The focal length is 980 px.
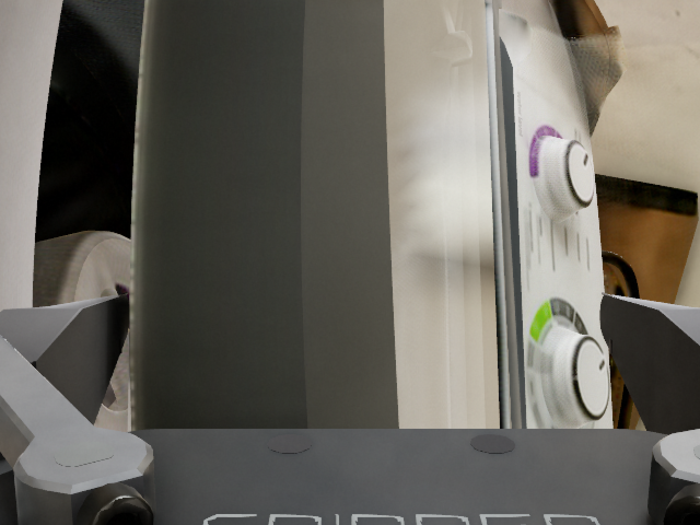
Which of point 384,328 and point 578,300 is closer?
point 384,328

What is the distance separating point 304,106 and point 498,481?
0.311 feet

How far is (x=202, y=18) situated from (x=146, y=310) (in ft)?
0.175

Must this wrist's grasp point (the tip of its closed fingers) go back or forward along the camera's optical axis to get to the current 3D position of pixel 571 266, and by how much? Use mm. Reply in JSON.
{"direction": "forward", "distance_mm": 485}

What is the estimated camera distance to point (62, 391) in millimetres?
136

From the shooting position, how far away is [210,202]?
0.166 meters

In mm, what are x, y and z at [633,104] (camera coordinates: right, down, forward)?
(240, -134, 833)

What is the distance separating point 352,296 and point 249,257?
2.3cm

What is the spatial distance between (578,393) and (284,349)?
18.86 inches

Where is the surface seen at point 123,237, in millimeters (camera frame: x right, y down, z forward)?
(-118, -13, 505)

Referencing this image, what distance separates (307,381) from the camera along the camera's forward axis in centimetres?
15.9

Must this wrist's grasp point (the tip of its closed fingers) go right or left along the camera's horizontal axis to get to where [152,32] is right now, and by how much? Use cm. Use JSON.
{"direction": "left", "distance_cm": 3.8}

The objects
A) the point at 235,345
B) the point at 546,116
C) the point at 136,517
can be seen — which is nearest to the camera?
the point at 136,517

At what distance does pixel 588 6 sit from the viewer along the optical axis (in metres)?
0.696

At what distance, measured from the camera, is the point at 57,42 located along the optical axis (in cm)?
64.7

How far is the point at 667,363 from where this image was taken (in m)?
0.145

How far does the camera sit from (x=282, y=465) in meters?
0.092

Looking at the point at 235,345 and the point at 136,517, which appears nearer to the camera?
the point at 136,517

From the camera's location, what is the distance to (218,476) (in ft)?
0.293

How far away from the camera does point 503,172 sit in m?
0.525

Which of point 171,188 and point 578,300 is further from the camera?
point 578,300

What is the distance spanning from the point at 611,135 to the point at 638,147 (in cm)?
2.4

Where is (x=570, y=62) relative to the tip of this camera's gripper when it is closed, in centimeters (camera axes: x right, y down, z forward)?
(16.0, -15.3, 53.3)

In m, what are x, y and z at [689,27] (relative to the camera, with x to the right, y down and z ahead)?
(0.287, -0.198, 0.832)

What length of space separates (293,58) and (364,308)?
0.047 m

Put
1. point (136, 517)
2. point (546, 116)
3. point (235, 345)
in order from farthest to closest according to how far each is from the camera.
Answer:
point (546, 116) > point (235, 345) > point (136, 517)

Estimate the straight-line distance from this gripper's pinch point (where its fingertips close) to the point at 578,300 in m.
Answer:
0.511
